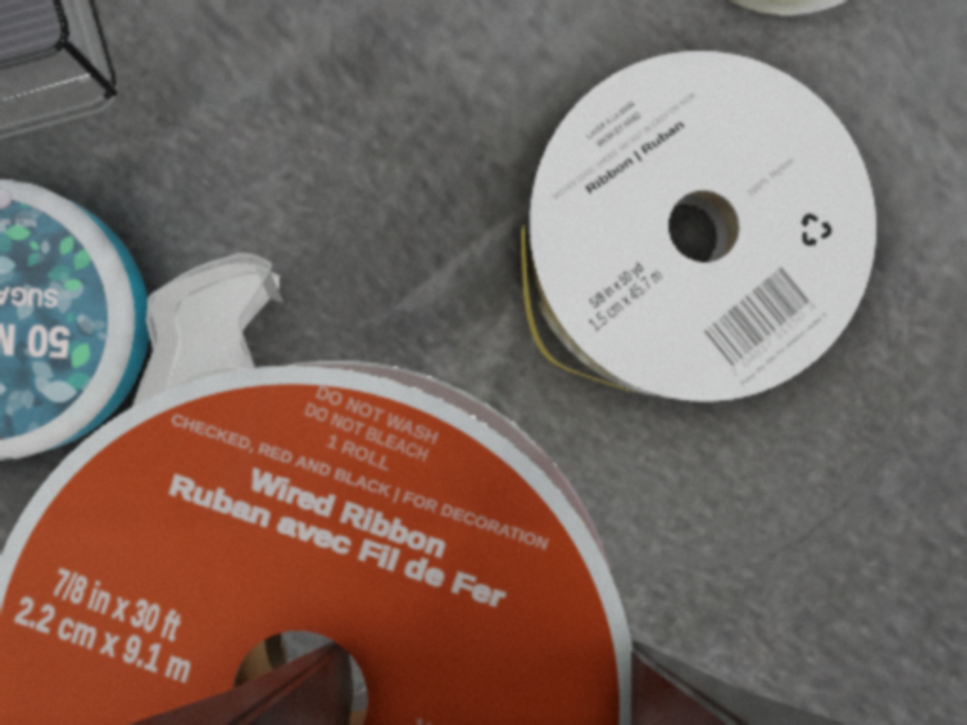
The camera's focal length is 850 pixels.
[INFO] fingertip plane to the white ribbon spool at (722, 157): 15 centimeters
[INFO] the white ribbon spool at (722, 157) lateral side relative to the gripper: Right
